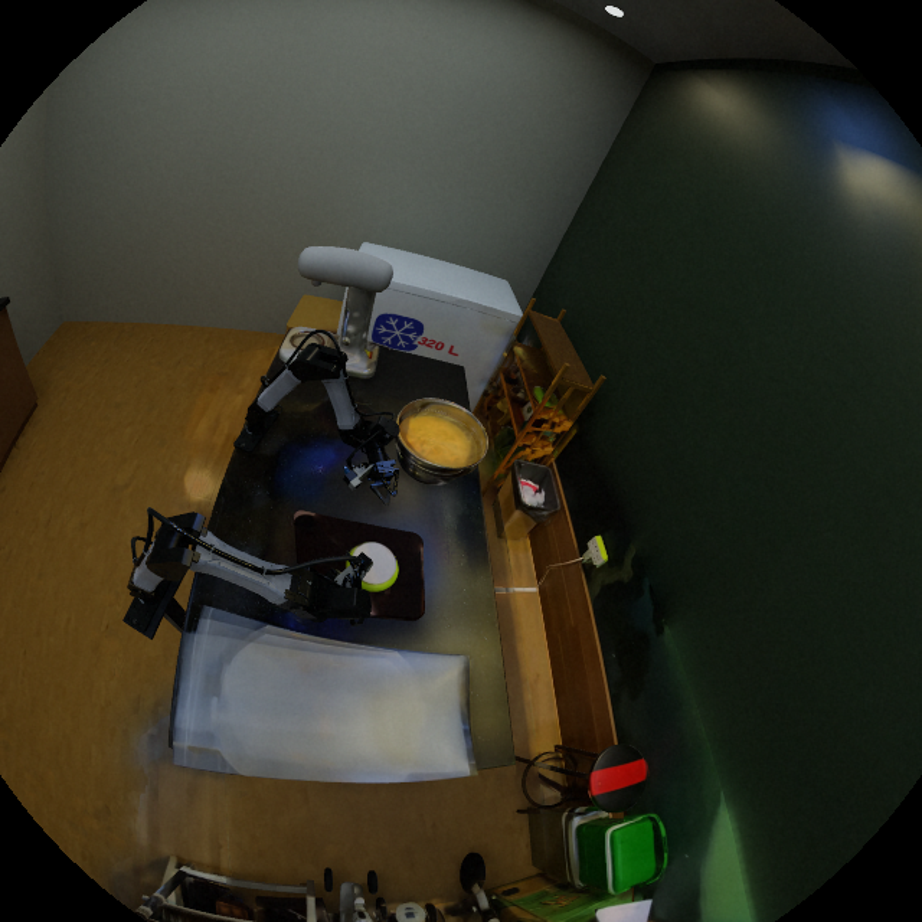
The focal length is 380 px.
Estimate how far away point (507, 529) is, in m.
2.251
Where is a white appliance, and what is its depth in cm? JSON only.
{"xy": [360, 275], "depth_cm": 118.5}
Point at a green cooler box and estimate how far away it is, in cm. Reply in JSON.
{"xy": [604, 850], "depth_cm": 80.9}
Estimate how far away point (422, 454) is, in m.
1.200
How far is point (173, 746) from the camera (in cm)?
49.4
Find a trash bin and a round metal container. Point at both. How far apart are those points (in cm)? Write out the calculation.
Trash bin: pixel (517, 513), depth ~ 210.1 cm
Round metal container: pixel (427, 457), depth ~ 119.8 cm
Gap in the image plane ~ 51.9 cm
Depth gap = 210.1 - 119.8 = 90.3 cm
Straight-line distance = sqrt(gap in the image plane**2 + depth gap**2) = sqrt(51.9**2 + 90.3**2) = 104.2 cm
